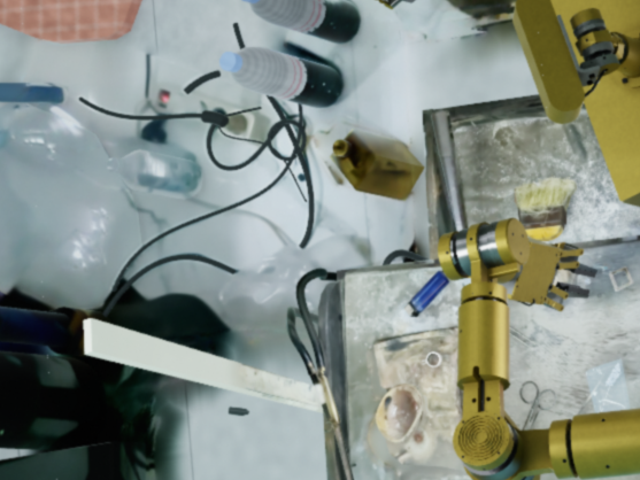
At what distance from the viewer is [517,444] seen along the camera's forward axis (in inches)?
129.58

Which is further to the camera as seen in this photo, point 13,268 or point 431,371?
point 13,268

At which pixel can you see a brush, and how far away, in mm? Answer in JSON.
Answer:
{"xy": [548, 223], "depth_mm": 3903}

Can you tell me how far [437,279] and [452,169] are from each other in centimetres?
18.3

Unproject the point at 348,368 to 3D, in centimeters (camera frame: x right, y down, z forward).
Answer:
(4.3, 19.2, 394.5)

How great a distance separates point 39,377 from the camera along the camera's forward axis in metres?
4.87

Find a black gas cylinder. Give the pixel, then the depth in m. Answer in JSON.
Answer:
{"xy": [23, 385], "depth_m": 4.813}

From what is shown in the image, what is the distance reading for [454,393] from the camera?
3.83 meters

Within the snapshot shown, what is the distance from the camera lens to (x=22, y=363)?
191.09 inches

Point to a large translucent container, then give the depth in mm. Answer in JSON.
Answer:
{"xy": [87, 237], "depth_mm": 5065}

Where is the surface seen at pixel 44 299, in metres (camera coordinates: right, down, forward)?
(-0.535, 0.115, 5.122)

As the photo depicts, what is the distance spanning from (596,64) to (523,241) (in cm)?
39.3

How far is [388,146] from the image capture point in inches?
183.93

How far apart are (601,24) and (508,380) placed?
497 mm

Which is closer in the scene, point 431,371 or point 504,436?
point 504,436

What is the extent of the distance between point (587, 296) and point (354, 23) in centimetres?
119.2

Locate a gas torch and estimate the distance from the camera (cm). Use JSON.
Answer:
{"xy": [326, 399], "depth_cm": 389.4}

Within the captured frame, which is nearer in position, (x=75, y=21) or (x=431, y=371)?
(x=431, y=371)

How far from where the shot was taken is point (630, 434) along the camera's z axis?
3.24m

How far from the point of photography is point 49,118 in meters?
5.16

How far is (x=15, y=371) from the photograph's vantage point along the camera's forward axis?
4813mm
